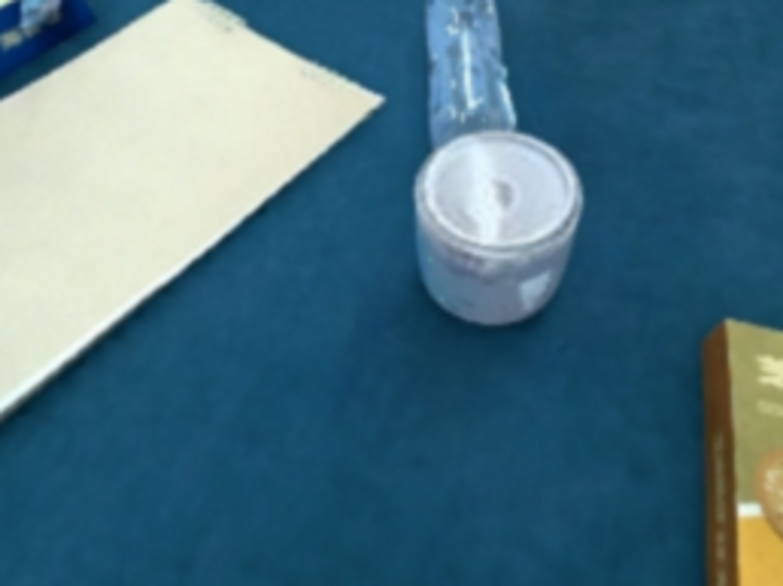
Q1. How wide is the round container near (x=538, y=198), so I know how far to open the claw? In cm, please. Roughly is fine.
A1. 7

Q2. Which would the camera see as farther away: the round container near (x=538, y=198) or the clear plastic bottle near (x=471, y=50)?
A2. clear plastic bottle

Q3. The clear plastic bottle near (x=471, y=50) is how far from the round container near (x=538, y=198)? In cm, please. Roughly is fine.
A3. 13

